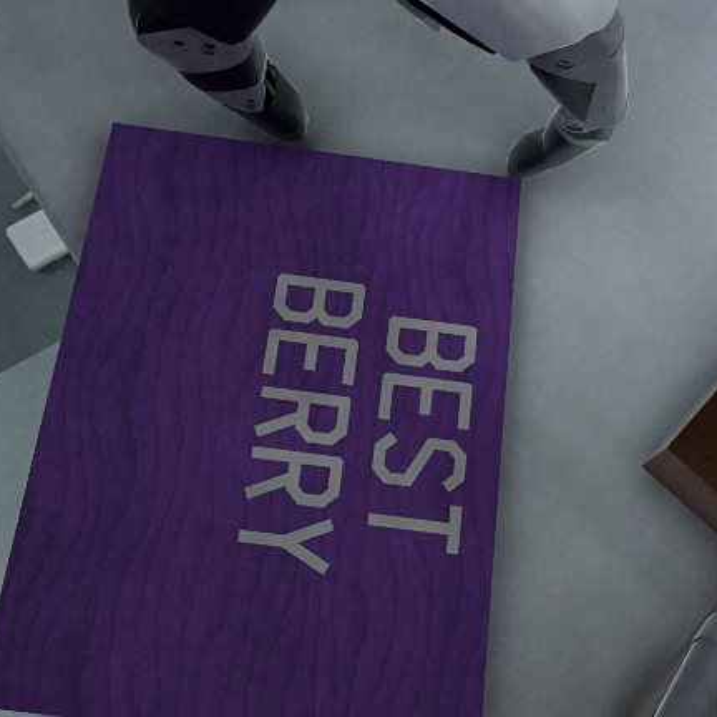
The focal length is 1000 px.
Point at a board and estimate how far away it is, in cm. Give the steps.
Location: (191, 407)
Endpoints: (43, 414), (499, 477)
Size in pixels = √((499 - 43)² + (477 - 414)²) = 460 px
Actual size ≈ 11.2 cm
Distance = focal length · actual size / size in pixels = 1000 · 11.2 / 460 = 24.3 cm
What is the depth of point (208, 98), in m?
0.283
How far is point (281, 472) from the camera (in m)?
0.241
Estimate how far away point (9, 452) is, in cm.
59.2
